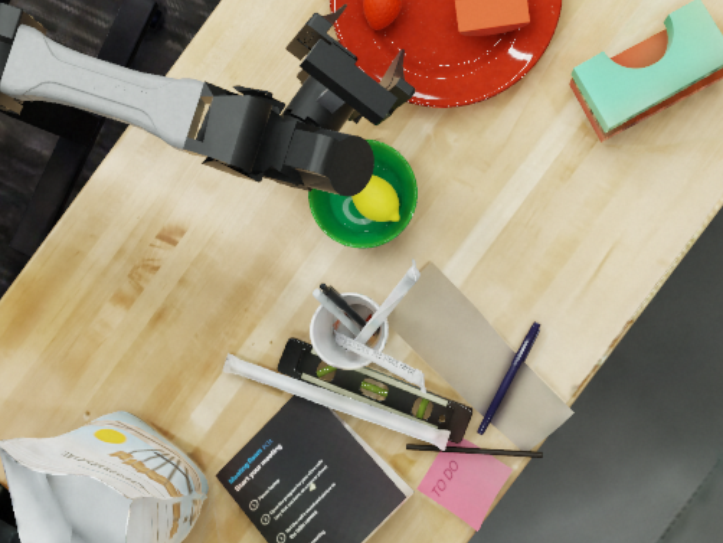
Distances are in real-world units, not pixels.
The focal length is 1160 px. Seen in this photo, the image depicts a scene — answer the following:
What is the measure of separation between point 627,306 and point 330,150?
0.422 m

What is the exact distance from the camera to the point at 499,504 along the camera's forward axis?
226.2 cm

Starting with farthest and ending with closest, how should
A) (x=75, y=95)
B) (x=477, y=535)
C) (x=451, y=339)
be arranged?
(x=477, y=535) > (x=451, y=339) > (x=75, y=95)

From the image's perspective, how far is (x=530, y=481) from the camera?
2256mm

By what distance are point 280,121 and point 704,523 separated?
1.478 m

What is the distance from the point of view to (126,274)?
133.8 cm

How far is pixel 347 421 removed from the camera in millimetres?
1310

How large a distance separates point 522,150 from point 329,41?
0.297 metres

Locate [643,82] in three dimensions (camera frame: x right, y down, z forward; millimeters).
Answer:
(293, -197, 1216)

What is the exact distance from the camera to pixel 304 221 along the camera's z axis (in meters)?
1.320

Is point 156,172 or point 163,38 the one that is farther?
point 163,38

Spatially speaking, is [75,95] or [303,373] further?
[303,373]

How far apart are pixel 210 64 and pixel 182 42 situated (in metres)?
1.046

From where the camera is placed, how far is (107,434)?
124.1cm

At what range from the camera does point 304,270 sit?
131.9cm

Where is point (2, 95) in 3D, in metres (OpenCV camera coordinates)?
(-0.335, -0.164, 1.066)

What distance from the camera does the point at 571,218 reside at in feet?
4.240
